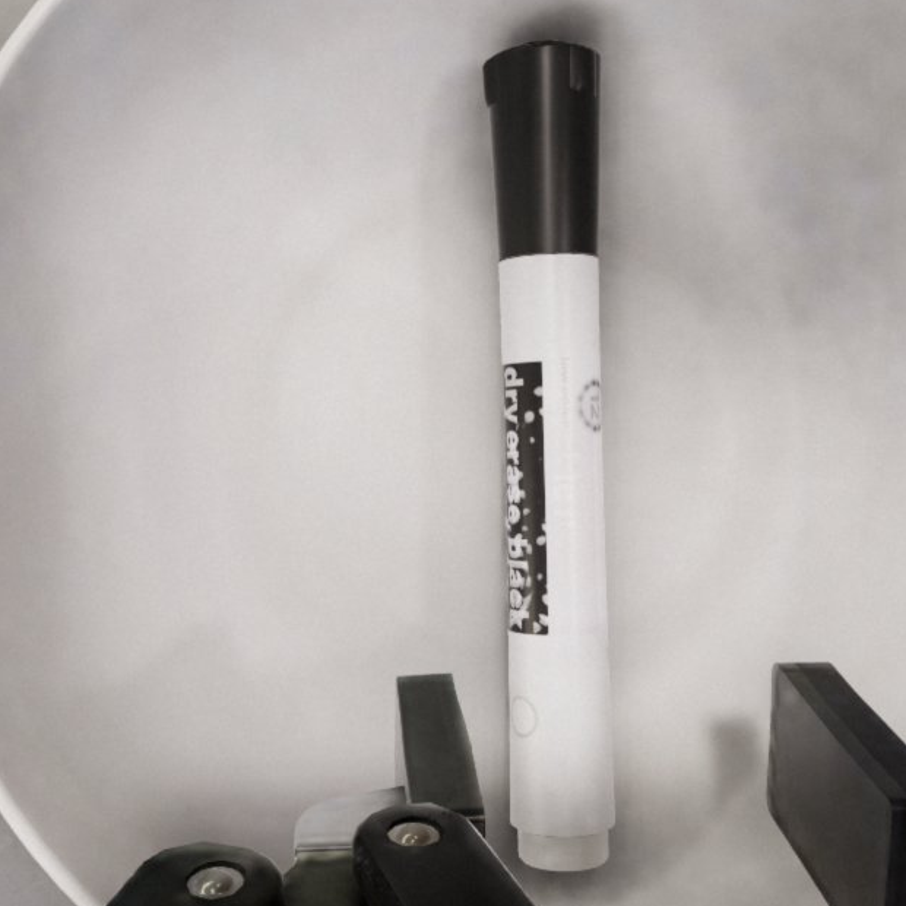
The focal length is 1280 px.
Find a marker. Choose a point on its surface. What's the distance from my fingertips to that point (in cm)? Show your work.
Where the fingertips would meet: at (609, 733), depth ≈ 16.9 cm
Marker: at (544, 374), depth ≈ 19.6 cm
Ahead = object depth − fingertip depth = 19.6 − 16.9 = 2.7 cm
Right of the fingertips ≈ -0.6 cm
Down from the fingertips ≈ -4.9 cm
Total distance = √(ahead² + right² + down²) = √(2.7² + (-0.6)² + (-4.9)²) = 5.6 cm
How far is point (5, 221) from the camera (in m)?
0.17
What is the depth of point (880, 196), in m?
0.20
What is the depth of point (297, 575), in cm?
22.2
